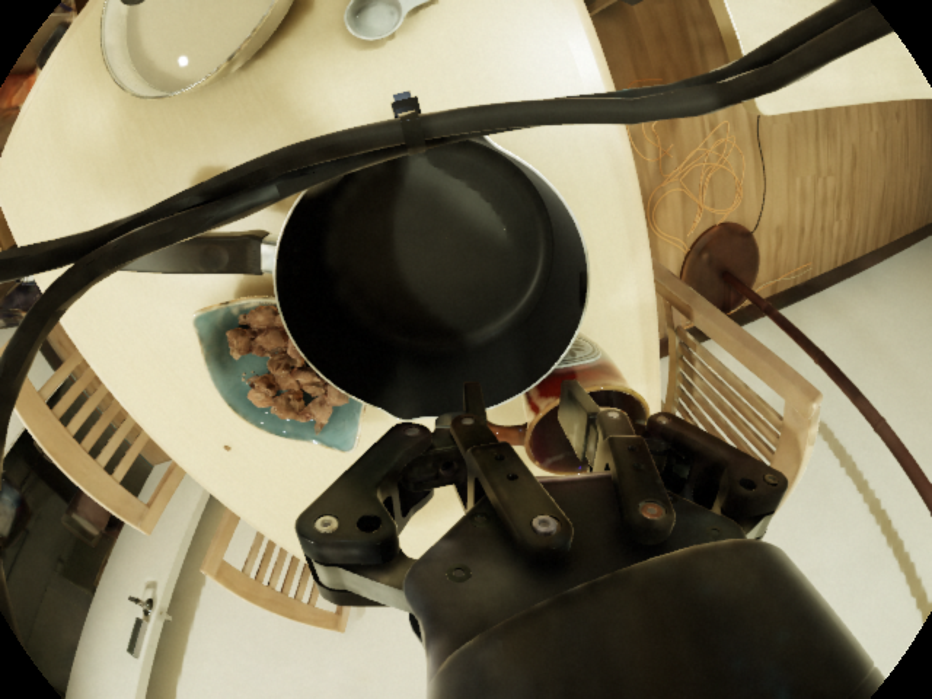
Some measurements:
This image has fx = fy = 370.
Does reaching the spot at (356, 114) mean moving the hand left or right?
Answer:
Left.
Work out how much the end effector should move sideways and vertically to point at the spot at (163, 284).
Answer:
Left: 34.3 cm, up: 5.1 cm.
In 3D, how far are the fingertips from the spot at (133, 184)?
Answer:
Around 40.5 cm.
How big a vertical shift, in the gripper's frame, aims the gripper at the spot at (356, 114)?
Answer:
Up: 17.5 cm.
How far must the end effector move forward until its tips are level with the spot at (163, 284)?
Answer:
Around 16.1 cm.
If we only count the gripper's forward direction, how far is the spot at (356, 114) from the fingertips?
Answer:
Around 12.0 cm.
